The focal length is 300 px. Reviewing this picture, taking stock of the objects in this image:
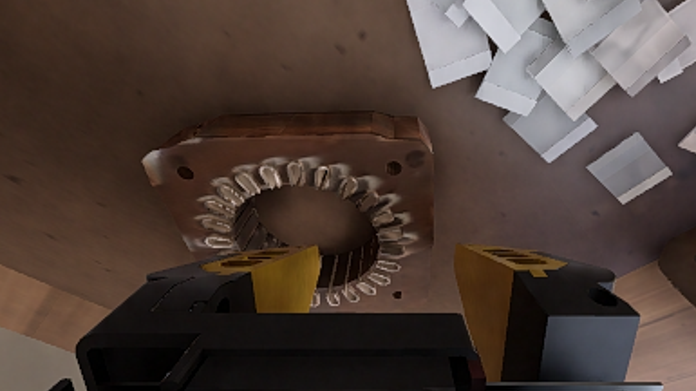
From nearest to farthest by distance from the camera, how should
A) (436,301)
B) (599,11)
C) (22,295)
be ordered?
1. (599,11)
2. (436,301)
3. (22,295)

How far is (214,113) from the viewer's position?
149 mm

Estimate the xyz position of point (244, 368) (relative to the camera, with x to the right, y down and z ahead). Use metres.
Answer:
(-0.015, 0.027, 0.053)

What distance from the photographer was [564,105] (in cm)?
11.2

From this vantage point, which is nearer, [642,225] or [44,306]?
[642,225]

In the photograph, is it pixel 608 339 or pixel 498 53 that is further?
pixel 498 53

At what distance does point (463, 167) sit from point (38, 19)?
18.9 centimetres

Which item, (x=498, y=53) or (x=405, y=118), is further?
(x=405, y=118)

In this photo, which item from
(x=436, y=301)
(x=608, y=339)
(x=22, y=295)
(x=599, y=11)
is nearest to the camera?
(x=608, y=339)

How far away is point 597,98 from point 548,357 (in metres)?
0.109

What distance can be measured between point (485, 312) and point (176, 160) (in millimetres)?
133

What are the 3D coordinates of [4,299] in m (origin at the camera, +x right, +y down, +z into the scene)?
(-0.260, 0.077, 0.288)

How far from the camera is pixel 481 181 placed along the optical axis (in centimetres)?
14.8

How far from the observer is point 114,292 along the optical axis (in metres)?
0.251

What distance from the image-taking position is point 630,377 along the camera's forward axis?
0.248 metres

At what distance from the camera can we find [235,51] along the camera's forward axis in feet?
0.424

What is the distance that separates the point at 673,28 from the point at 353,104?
12.6 cm

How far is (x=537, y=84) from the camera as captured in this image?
11.0 cm

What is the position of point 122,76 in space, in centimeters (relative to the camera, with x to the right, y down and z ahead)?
(-9.5, -5.3, 14.5)

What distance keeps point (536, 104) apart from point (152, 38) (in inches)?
6.40

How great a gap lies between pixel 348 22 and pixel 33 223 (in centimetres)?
22.6

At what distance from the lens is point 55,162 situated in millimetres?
182

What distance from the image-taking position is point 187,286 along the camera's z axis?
7.3 centimetres
